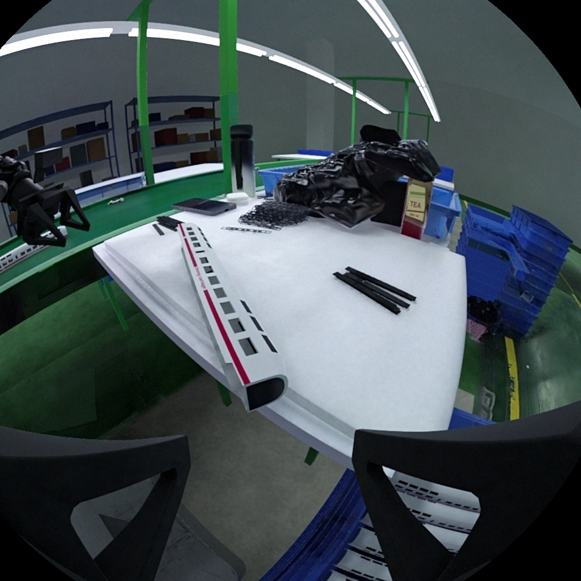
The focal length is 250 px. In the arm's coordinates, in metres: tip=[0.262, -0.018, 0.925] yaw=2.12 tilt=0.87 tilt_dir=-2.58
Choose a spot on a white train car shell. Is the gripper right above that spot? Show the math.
White train car shell: pixel (259, 371)
Where the gripper would land: (273, 520)
Offset right in the picture ≈ -0.007 m
Offset up in the picture ≈ 0.058 m
Picture right, in the arm's axes = (cos(yaw), sin(yaw)) = (cos(2.12), sin(2.12)) = (-0.522, 0.853)
Picture up, in the arm's axes = (-sin(yaw), cos(yaw)) = (-0.853, -0.522)
Move = offset right × picture right + offset up × picture up = -0.007 × (-0.522, 0.853) + 0.058 × (-0.853, -0.522) = (-0.046, -0.036) m
New position = tip + move = (0.262, -0.018) + (-0.046, -0.036) = (0.216, -0.054) m
Distance to move = √((-0.046)² + (-0.036)²) = 0.058 m
Lined up (within 0.02 m)? 0.058 ≥ 0.02, so no
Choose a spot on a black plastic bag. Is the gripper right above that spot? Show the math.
Black plastic bag: pixel (355, 189)
Where the gripper would land: (273, 520)
Offset right in the picture ≈ 0.153 m
Offset up in the picture ≈ 0.398 m
Picture right, in the arm's axes = (cos(yaw), sin(yaw)) = (cos(2.12), sin(2.12)) = (-0.522, 0.853)
Picture up, in the arm's axes = (-sin(yaw), cos(yaw)) = (-0.853, -0.522)
Move = offset right × picture right + offset up × picture up = 0.153 × (-0.522, 0.853) + 0.398 × (-0.853, -0.522) = (-0.419, -0.077) m
New position = tip + move = (0.262, -0.018) + (-0.419, -0.077) = (-0.157, -0.095) m
Distance to move = √((-0.419)² + (-0.077)²) = 0.426 m
Lined up (within 0.02 m)? 0.426 ≥ 0.02, so no
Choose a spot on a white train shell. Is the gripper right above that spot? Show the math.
White train shell: pixel (344, 550)
Where the gripper would land: (273, 520)
Offset right in the picture ≈ 0.106 m
Offset up in the picture ≈ -0.081 m
Picture right, in the arm's axes = (cos(yaw), sin(yaw)) = (cos(2.12), sin(2.12)) = (-0.522, 0.853)
Picture up, in the arm's axes = (-sin(yaw), cos(yaw)) = (-0.853, -0.522)
Move = offset right × picture right + offset up × picture up = 0.106 × (-0.522, 0.853) + (-0.081) × (-0.853, -0.522) = (0.014, 0.133) m
New position = tip + move = (0.262, -0.018) + (0.014, 0.133) = (0.276, 0.115) m
Distance to move = √(0.014² + 0.133²) = 0.134 m
Lined up (within 0.02 m)? 0.134 ≥ 0.02, so no
